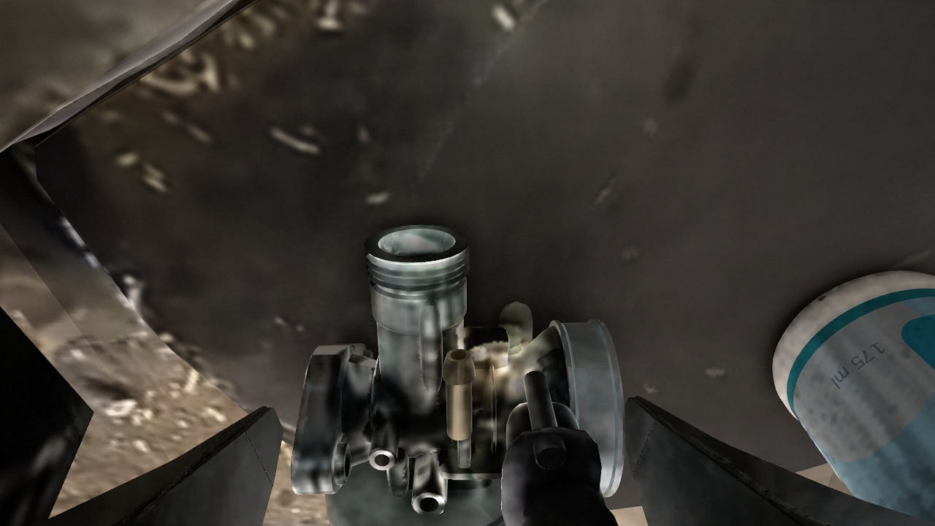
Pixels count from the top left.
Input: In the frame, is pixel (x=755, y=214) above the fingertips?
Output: yes
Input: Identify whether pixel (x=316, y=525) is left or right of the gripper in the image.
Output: left
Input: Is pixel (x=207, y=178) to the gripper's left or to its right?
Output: left
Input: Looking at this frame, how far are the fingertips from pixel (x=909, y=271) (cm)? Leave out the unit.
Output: 12.9
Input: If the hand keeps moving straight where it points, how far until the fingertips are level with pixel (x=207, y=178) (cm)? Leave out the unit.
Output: 3.8
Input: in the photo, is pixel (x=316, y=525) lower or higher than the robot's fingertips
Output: lower
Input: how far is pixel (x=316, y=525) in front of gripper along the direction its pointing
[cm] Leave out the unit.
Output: 3.5
